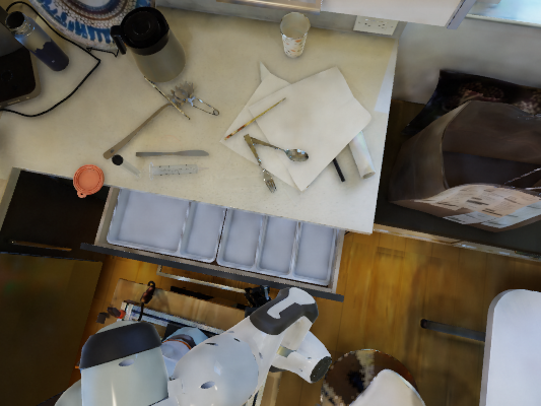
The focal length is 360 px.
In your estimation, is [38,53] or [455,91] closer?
[38,53]

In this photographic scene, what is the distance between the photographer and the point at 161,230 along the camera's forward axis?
1217mm

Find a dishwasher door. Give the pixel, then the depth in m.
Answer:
(34, 303), 1.342 m

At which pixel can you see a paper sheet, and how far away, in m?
(337,115), 1.050 m

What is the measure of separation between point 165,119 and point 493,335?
4.011 ft

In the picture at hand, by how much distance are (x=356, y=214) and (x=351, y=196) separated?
55 millimetres

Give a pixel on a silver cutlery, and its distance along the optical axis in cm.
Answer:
(301,157), 107.3 cm

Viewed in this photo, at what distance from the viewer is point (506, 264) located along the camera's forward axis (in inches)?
74.35

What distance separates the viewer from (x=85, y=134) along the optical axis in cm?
112.7

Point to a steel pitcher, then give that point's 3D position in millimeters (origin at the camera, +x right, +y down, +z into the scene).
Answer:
(170, 65), at (-303, -414, 1085)

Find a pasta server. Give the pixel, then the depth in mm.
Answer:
[120, 146], 1107 mm

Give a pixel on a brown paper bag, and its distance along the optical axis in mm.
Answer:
[485, 167], 1471 mm

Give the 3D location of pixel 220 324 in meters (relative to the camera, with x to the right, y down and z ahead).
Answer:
(-0.160, 0.390, 1.164)

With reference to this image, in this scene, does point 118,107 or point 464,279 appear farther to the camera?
point 464,279

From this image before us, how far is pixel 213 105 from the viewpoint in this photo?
113.2cm

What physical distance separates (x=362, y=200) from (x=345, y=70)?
1.371 ft

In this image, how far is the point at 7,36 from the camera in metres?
1.098

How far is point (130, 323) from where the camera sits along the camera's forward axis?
0.488 m

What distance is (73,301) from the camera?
1.614 metres

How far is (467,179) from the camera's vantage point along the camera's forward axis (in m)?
1.464

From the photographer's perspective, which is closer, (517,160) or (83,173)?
(83,173)

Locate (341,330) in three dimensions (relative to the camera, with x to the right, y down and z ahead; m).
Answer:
(0.361, 0.647, 1.850)

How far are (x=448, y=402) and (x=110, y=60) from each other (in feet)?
6.810
